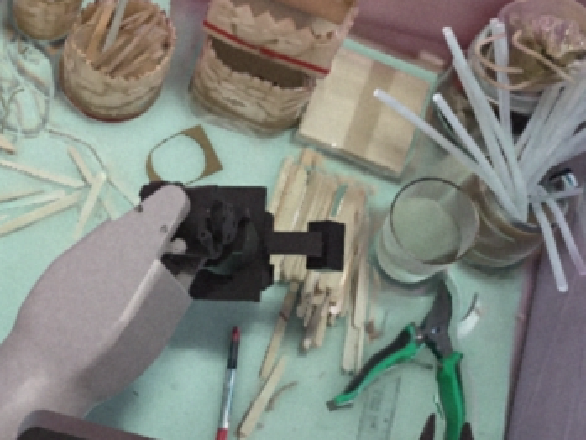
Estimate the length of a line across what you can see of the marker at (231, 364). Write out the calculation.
True size ~ 8.9 cm
Edge pixels: (224, 421), (236, 327)
Size in pixels = sqrt((236 - 224)**2 + (421 - 327)**2) = 95 px
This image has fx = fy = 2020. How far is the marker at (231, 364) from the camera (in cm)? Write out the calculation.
Distance = focal length * true size / size in pixels = 2020 * 8.9 / 95 = 189.2 cm
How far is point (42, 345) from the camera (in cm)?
162.9
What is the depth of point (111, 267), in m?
1.634
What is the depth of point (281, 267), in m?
1.919
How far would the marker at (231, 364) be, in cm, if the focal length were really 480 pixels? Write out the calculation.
Distance = focal length * true size / size in pixels = 480 * 8.9 / 95 = 45.0 cm
